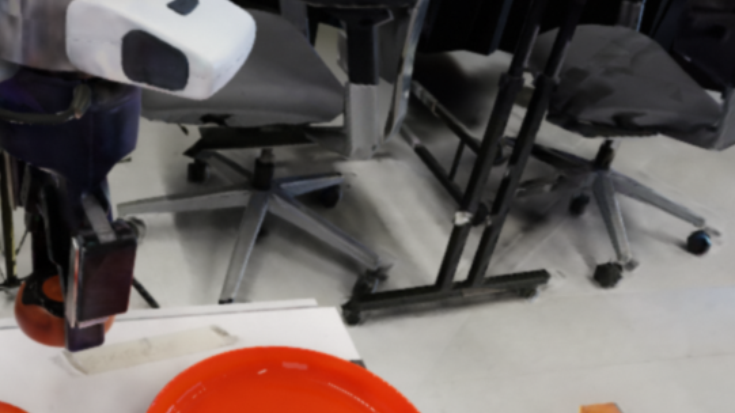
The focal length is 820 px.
Tell me the distance from the viewpoint to the surface at (x=432, y=371). Round it. Answer: 6 feet
Tell me the distance from the viewpoint to the surface at (x=141, y=300). Round it. Answer: 6 feet
Tell me the distance from the viewpoint to the surface at (x=446, y=401). Round it. Answer: 6 feet
